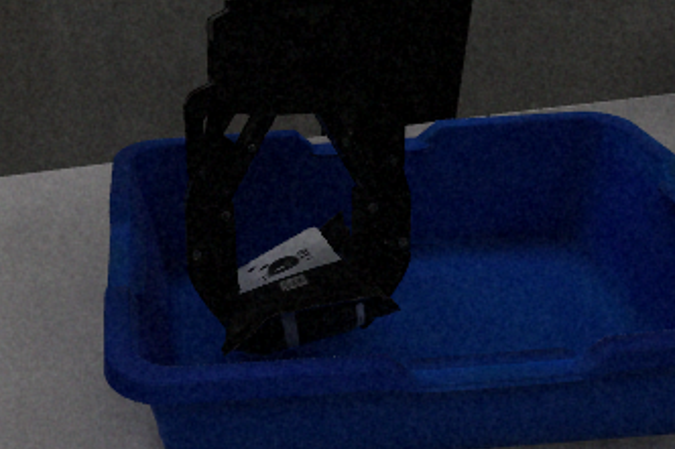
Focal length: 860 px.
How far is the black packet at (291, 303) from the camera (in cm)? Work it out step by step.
Physical size ≈ 7.4 cm
Edge pixels: (226, 339), (356, 268)
Apparent size = √((356 - 226)² + (339 - 268)²) = 148 px
Depth = focal length · physical size / apparent size = 860 · 7.4 / 148 = 43.0 cm
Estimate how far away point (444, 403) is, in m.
0.375
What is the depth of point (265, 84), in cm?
39.0
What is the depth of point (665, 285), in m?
0.469
